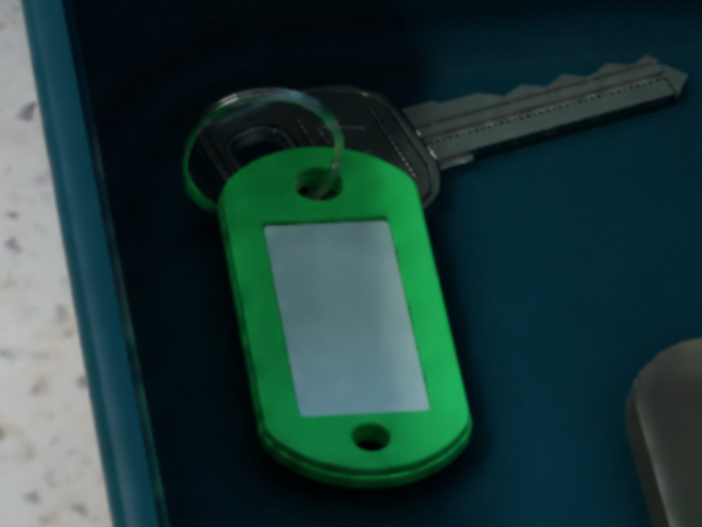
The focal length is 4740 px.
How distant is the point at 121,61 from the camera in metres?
0.51

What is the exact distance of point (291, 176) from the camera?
0.51 m

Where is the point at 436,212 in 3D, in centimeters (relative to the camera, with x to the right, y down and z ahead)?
(0.9, -0.6, 50.9)

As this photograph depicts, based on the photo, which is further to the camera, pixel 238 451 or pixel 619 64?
pixel 619 64

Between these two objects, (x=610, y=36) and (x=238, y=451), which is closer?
(x=238, y=451)

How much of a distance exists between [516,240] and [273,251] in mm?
27

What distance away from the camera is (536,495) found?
18.79 inches

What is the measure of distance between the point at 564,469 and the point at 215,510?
1.41 inches

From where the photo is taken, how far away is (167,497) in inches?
18.65

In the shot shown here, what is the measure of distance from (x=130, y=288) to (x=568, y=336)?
0.152 feet

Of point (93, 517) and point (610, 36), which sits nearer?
point (93, 517)

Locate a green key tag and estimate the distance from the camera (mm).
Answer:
(341, 309), 491 mm

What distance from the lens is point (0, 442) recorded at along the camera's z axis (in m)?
0.49

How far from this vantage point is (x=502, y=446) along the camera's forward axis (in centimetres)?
48.2

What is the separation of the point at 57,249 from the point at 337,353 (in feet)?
0.13

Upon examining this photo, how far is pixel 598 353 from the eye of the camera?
493mm

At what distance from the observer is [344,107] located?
51.9 cm

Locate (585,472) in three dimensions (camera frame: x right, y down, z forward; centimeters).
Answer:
(2.4, 2.1, 48.0)
